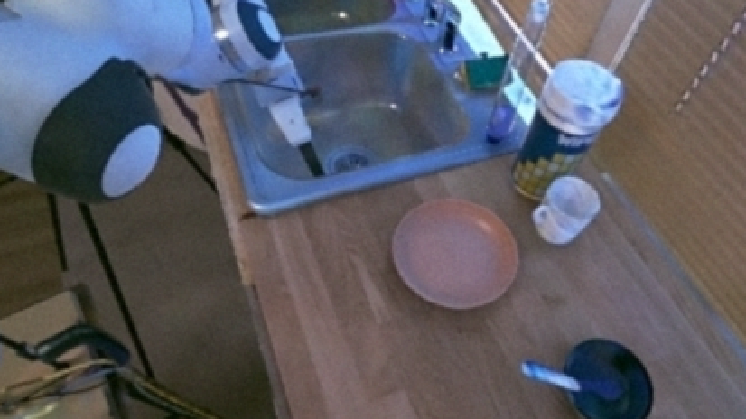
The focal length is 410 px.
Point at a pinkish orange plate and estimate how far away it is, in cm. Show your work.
Position in the image: (481, 262)
Opposite edges: (411, 210), (498, 297)
Apparent size = √((498 − 411)² + (297 − 210)²) = 123 px
True size ≈ 19.5 cm
Distance = focal length × true size ÷ apparent size = 410 × 19.5 ÷ 123 = 65.0 cm
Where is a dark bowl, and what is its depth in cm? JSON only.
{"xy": [629, 416], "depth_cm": 54.9}
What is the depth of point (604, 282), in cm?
67.2
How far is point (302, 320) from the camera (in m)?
0.586
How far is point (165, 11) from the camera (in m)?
0.371
